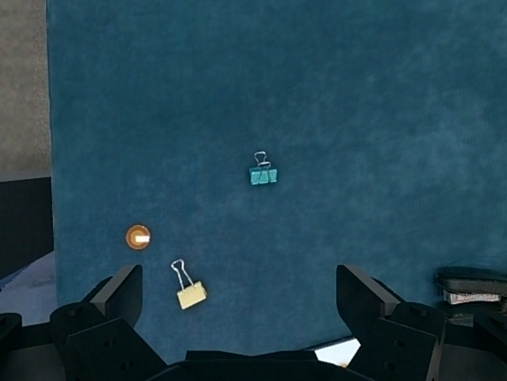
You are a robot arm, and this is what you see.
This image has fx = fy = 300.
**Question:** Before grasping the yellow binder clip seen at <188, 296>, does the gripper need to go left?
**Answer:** yes

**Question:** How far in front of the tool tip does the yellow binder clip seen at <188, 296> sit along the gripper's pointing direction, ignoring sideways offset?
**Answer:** 0.235 m

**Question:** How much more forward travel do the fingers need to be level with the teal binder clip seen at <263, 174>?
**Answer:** 0.234 m

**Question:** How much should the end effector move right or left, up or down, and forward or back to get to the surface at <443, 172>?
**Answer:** 0.277 m to the right; 0.037 m up; 0.251 m forward

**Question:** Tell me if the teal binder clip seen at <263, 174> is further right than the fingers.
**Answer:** yes

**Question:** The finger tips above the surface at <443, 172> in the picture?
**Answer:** no

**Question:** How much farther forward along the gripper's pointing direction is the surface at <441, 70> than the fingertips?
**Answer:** 0.252 m

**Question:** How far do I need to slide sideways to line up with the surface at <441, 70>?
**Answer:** 0.274 m to the right

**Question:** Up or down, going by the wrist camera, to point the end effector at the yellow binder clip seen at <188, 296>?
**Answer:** down

